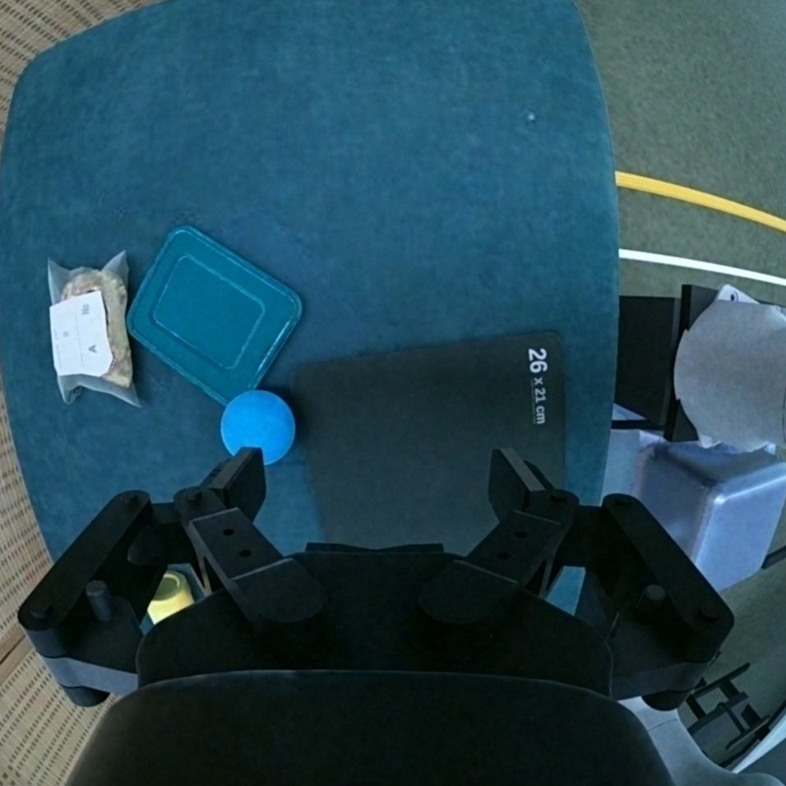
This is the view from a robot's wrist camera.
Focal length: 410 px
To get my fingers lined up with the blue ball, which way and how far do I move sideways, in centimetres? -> left 8.2 cm
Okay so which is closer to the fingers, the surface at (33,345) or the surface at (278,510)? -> the surface at (278,510)
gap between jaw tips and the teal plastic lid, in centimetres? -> approx. 25.8 cm
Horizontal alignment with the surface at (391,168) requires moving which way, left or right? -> right
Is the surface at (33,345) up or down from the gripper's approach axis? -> up
